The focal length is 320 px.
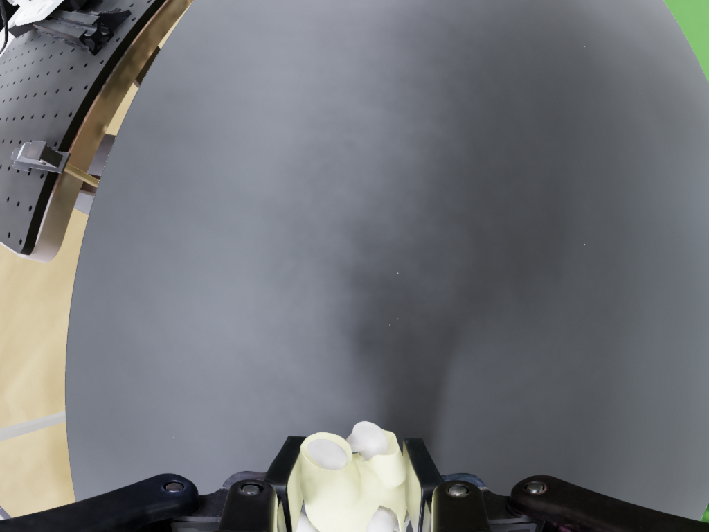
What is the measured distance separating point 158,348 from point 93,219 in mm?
112

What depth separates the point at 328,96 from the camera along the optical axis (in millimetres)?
187

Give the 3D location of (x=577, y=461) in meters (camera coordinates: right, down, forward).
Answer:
(0.152, 0.133, 0.152)

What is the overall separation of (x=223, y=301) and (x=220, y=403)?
6.0cm

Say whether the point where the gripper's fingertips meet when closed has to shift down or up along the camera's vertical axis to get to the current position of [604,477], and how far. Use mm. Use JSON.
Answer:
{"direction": "down", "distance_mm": 85}

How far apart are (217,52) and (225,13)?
55 mm

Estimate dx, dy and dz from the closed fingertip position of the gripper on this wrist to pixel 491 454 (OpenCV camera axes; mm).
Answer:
(81, 40, 52)

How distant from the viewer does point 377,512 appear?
79 mm

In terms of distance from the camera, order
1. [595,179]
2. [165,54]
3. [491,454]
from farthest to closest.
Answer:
[165,54]
[595,179]
[491,454]

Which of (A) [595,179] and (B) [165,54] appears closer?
(A) [595,179]

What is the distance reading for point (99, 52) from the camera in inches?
7.64

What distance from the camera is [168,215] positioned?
0.178m

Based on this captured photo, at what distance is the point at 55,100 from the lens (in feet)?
0.616

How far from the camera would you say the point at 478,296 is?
16.9 cm

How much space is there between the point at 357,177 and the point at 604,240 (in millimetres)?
173

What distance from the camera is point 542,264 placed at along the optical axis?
17.1 centimetres

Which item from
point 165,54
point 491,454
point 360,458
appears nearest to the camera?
point 360,458

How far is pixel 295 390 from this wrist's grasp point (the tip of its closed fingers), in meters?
0.068

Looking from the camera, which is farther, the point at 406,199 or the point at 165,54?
the point at 165,54

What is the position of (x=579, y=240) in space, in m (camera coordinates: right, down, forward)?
(0.146, -0.017, 0.172)

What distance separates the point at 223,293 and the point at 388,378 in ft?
0.337

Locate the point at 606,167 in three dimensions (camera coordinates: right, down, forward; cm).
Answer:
(18.9, -7.4, 18.0)

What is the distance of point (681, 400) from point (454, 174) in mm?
281

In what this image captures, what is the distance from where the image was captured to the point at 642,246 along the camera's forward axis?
171 mm

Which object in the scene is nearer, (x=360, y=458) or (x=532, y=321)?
(x=360, y=458)

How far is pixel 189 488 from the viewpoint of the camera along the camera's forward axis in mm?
55

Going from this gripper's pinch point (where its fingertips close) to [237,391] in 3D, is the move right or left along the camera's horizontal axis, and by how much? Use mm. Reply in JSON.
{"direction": "left", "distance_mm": 66}
